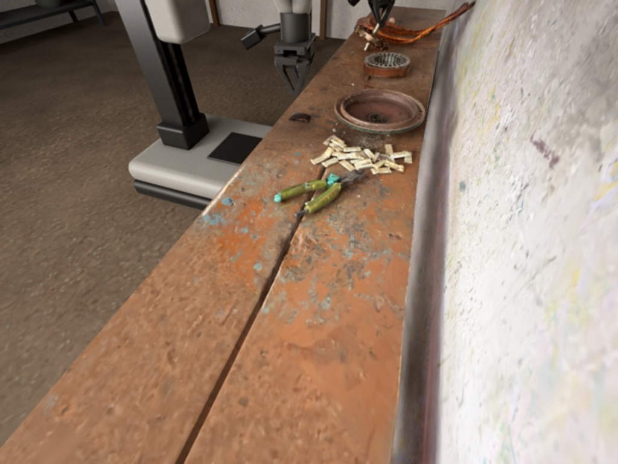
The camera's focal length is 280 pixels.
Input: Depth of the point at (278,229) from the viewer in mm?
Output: 460 millimetres
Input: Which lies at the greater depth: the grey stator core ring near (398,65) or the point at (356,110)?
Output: The grey stator core ring near (398,65)
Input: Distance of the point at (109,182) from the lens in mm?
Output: 1303 millimetres
